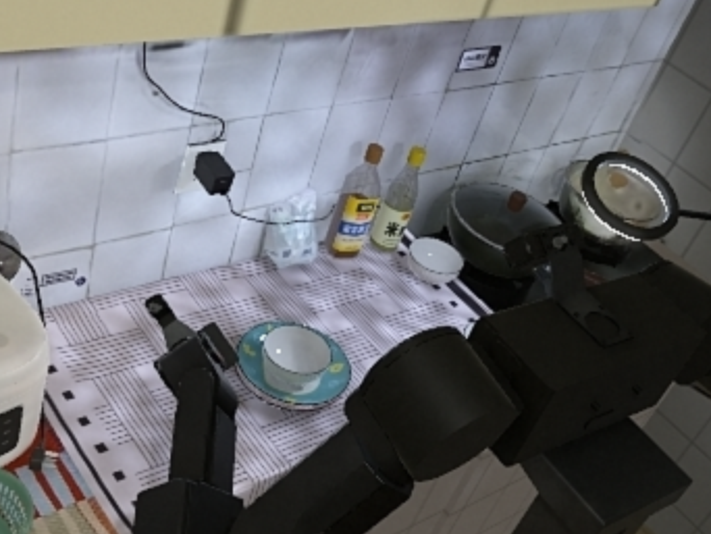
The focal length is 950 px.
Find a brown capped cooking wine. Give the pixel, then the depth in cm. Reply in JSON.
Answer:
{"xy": [362, 185], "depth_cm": 181.3}

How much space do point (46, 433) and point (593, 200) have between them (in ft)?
2.881

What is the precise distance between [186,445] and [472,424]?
37.8cm

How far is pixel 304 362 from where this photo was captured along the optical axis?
5.262 feet

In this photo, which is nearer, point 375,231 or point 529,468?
point 529,468

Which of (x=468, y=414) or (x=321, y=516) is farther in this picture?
(x=321, y=516)

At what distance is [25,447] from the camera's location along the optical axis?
4.318ft

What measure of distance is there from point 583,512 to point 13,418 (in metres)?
0.738

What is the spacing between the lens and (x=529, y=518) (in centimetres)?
104.6

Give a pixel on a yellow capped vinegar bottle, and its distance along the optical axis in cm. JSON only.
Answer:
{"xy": [400, 192], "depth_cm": 188.8}

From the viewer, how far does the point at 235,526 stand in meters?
0.969

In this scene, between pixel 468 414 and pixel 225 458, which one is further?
pixel 225 458

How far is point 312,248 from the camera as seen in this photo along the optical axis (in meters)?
1.857

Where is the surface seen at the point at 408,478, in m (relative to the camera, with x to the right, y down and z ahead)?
(0.052, 0.207, 0.918)

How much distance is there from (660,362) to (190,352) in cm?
55.2

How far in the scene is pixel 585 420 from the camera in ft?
3.324

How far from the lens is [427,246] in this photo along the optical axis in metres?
1.981

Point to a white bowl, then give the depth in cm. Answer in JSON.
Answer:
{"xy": [306, 360], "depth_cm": 160.6}

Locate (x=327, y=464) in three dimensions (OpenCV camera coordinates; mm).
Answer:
(-28, 195, 930)

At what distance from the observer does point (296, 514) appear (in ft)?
3.035
